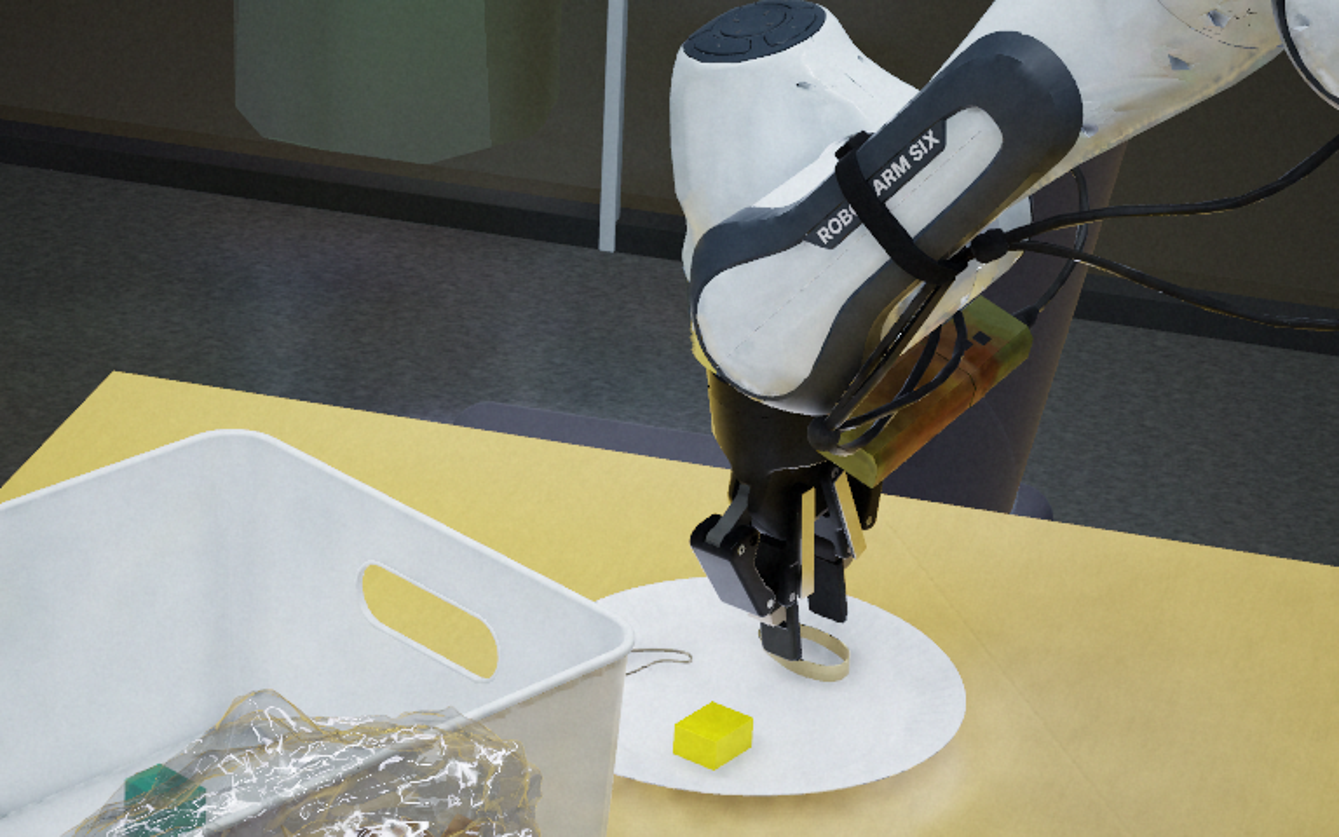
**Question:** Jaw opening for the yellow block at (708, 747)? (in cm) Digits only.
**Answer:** 4

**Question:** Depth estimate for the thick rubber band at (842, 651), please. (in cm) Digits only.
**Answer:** 221

